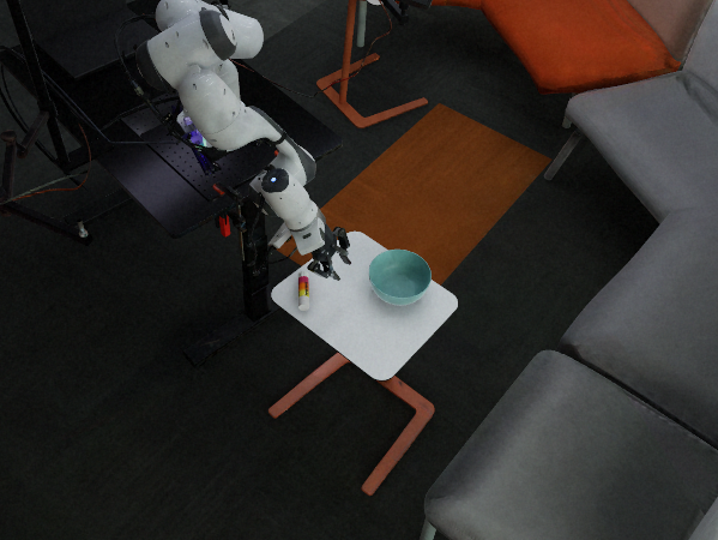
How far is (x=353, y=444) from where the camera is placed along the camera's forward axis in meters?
2.495

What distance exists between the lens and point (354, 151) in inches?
134.32

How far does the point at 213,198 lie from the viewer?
207.1 centimetres

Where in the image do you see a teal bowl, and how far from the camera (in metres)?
(406, 277), 2.141 metres

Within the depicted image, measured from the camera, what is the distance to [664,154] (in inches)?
110.71

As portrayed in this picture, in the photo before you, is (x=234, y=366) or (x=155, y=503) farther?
(x=234, y=366)

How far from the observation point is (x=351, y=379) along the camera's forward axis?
8.704ft

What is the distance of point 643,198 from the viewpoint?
9.250 ft

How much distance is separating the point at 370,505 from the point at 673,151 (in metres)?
1.672

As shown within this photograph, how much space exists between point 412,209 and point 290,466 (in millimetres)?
1247

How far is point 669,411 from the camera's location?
7.148 feet

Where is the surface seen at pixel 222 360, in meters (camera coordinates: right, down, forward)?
(-0.479, 0.317, 2.673)

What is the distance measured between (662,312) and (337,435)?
1.093 meters

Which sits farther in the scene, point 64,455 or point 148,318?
point 148,318

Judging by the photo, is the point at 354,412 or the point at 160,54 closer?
the point at 160,54

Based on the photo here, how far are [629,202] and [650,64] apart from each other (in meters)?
0.578

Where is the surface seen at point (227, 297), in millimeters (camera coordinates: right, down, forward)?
(-493, 101, 2852)

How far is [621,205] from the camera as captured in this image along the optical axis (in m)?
3.286
